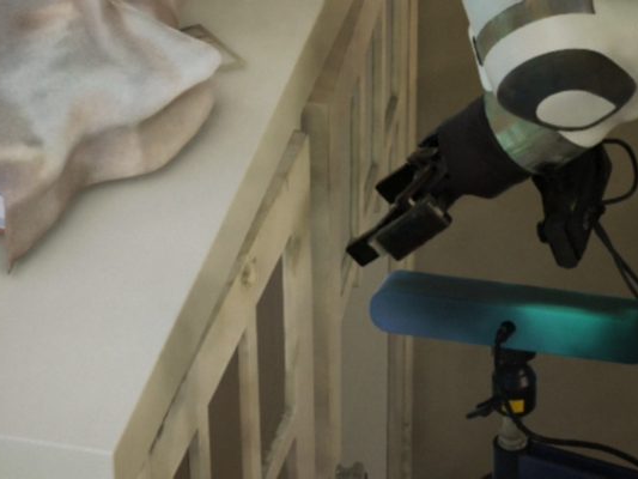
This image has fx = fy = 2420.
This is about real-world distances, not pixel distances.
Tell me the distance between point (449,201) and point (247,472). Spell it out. One foot
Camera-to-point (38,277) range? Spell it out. Five feet
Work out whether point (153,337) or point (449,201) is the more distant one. Point (449,201)
